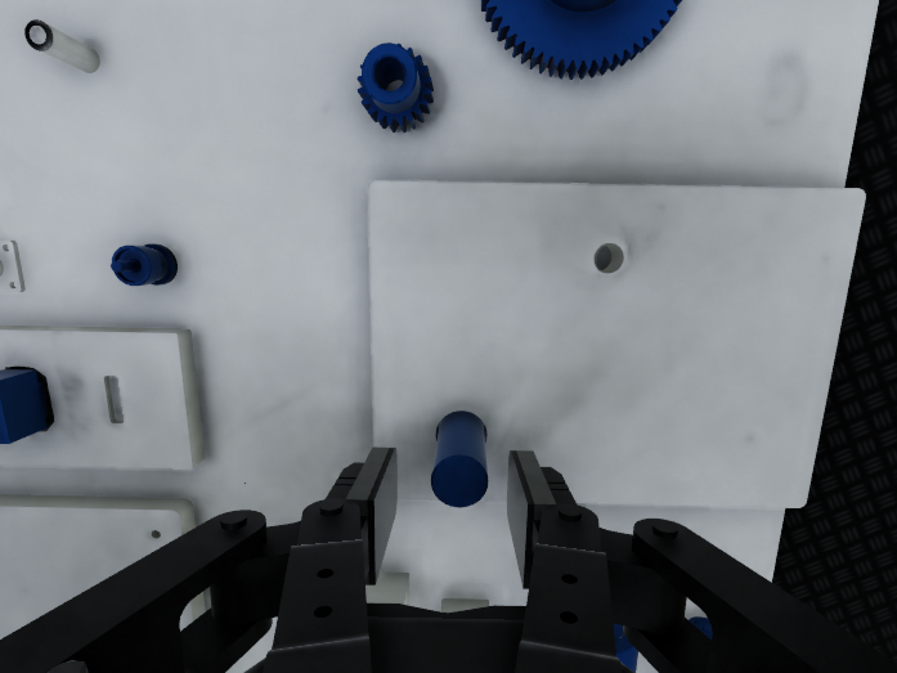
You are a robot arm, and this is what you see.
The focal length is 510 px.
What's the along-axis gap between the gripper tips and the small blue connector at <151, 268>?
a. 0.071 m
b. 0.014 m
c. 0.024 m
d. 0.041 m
c
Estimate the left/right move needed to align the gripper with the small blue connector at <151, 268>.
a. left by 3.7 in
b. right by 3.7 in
a
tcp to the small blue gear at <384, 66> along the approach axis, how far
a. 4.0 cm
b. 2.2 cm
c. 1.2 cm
b
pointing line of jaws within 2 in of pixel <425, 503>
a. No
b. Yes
b
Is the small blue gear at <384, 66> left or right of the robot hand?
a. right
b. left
b
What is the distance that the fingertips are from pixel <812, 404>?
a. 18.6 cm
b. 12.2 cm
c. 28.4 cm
b
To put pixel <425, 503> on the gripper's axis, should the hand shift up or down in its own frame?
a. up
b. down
b
